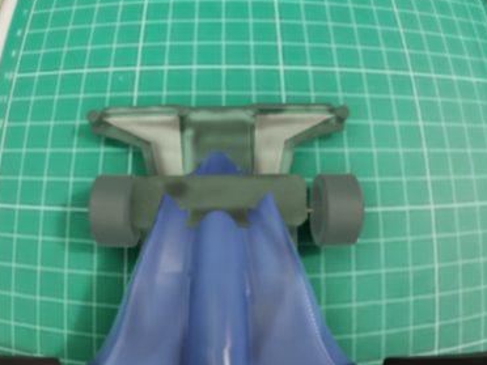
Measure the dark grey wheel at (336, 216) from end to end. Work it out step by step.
True size ≈ 2.0 cm
Endpoints: (336, 173), (336, 245)
Apparent size = 245 - 173 = 72 px
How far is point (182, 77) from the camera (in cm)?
12.9
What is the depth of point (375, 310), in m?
0.107
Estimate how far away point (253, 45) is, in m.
0.132
